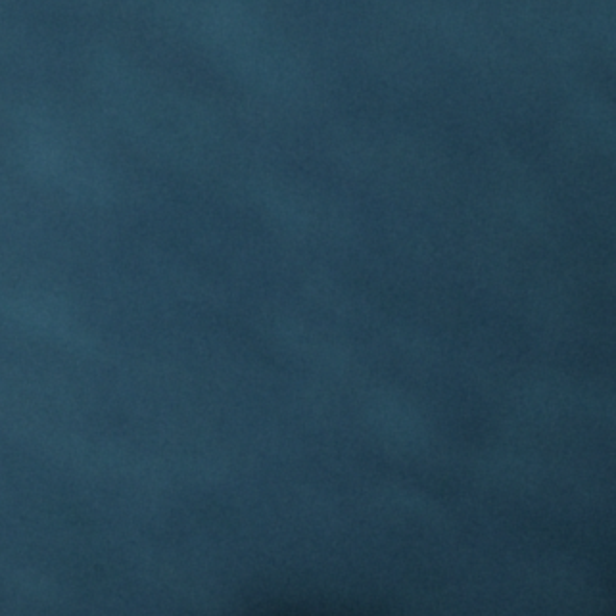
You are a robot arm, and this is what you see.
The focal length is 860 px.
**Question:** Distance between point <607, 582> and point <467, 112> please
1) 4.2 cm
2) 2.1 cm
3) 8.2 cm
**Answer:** 3

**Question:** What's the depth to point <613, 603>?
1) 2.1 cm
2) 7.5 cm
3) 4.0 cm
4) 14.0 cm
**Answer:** 4

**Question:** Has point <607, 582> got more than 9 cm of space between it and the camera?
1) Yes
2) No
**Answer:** 1

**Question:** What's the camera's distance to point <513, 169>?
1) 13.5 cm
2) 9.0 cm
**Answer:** 1

